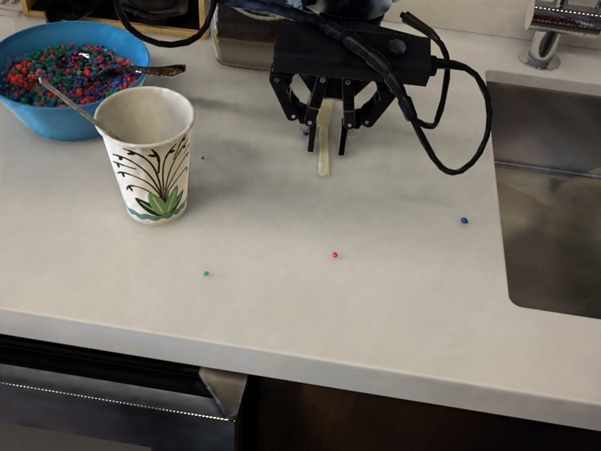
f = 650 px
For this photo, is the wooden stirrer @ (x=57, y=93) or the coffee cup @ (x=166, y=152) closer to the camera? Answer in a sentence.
It looks like the wooden stirrer is nearer.

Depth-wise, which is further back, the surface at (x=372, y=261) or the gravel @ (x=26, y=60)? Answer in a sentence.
My answer is the gravel @ (x=26, y=60).

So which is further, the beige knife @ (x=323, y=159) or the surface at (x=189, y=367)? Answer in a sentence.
I'd go with the beige knife @ (x=323, y=159).

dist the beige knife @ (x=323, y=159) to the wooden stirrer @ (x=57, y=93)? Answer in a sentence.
I get 31.1 cm.

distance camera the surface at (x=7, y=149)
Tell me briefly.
Roughly 70.8 cm.

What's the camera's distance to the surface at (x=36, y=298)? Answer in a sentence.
It's roughly 57.6 cm from the lens.

